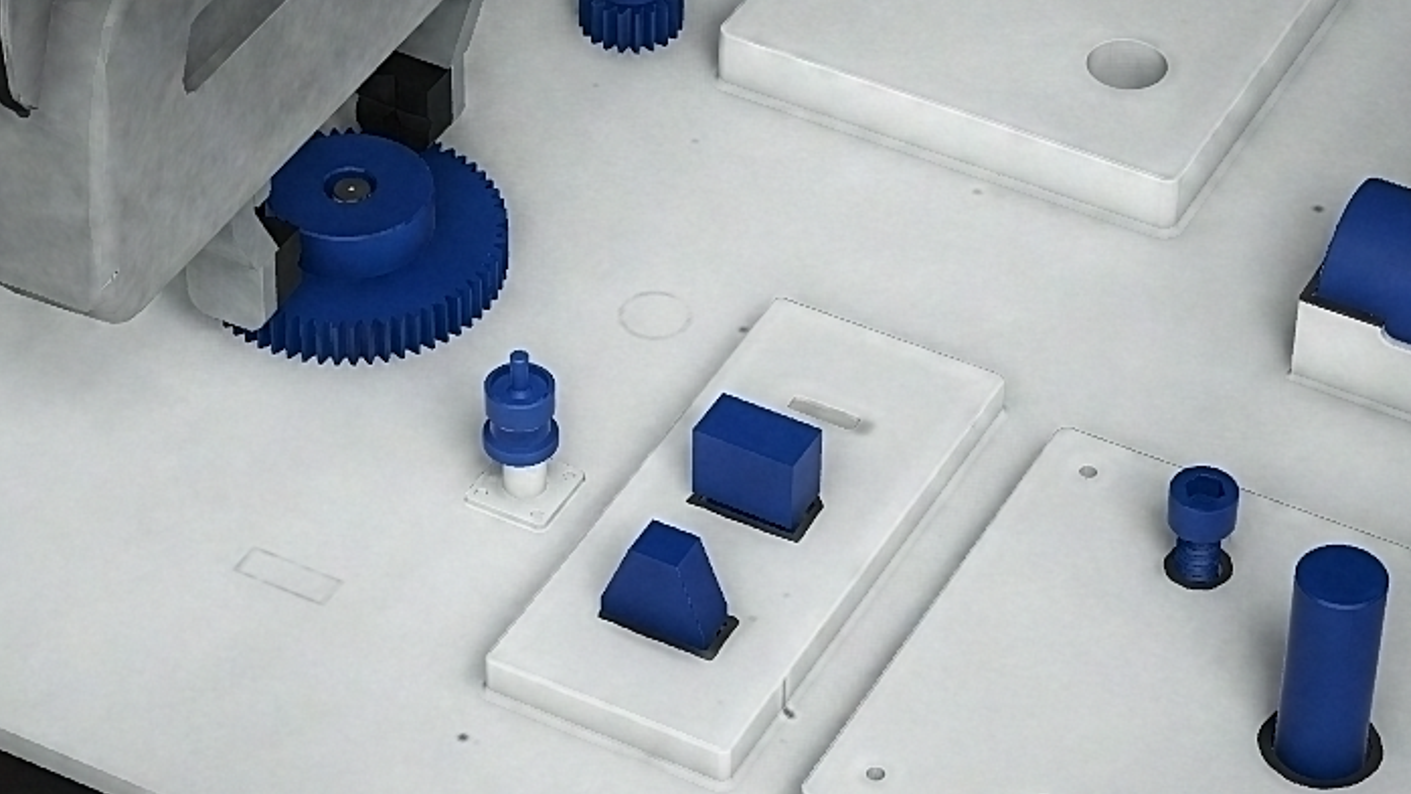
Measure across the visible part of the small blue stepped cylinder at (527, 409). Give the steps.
True span ≈ 1.3 cm
Endpoints: (484, 409), (554, 409)
Span in pixels = 554 - 484 = 70 px
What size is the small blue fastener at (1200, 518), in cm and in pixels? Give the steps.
True span ≈ 2.2 cm
Endpoints: (1195, 581), (1206, 466)
Span in pixels = √((1206 - 1195)² + (581 - 466)²) = 116 px
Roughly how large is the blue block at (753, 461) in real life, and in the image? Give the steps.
True span ≈ 2.6 cm
Endpoints: (692, 438), (819, 486)
Span in pixels = √((819 - 692)² + (486 - 438)²) = 136 px
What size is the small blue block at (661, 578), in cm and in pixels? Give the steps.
True span ≈ 2.2 cm
Endpoints: (621, 563), (726, 603)
Span in pixels = √((726 - 621)² + (603 - 563)²) = 112 px
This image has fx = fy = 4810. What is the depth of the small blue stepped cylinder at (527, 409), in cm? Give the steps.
Distance from the camera = focal length · true span / span in pixels = 4810 · 1.3 / 70 = 89.3 cm
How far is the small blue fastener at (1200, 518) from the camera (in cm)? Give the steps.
Distance from the camera = focal length · true span / span in pixels = 4810 · 2.2 / 116 = 91.2 cm
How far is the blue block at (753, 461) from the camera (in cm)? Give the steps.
Distance from the camera = focal length · true span / span in pixels = 4810 · 2.6 / 136 = 92.0 cm
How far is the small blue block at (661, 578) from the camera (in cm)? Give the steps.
Distance from the camera = focal length · true span / span in pixels = 4810 · 2.2 / 112 = 94.5 cm
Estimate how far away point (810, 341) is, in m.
0.945
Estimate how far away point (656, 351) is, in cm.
95.5
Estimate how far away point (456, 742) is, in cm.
87.1
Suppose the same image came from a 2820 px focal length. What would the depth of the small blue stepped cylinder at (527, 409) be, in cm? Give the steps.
Distance from the camera = focal length · true span / span in pixels = 2820 · 1.3 / 70 = 52.4 cm
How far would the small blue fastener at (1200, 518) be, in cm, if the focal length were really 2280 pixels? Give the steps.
Distance from the camera = focal length · true span / span in pixels = 2280 · 2.2 / 116 = 43.2 cm
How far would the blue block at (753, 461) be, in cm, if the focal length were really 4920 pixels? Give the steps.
Distance from the camera = focal length · true span / span in pixels = 4920 · 2.6 / 136 = 94.1 cm
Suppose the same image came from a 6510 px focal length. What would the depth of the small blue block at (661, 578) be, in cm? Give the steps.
Distance from the camera = focal length · true span / span in pixels = 6510 · 2.2 / 112 = 127.9 cm
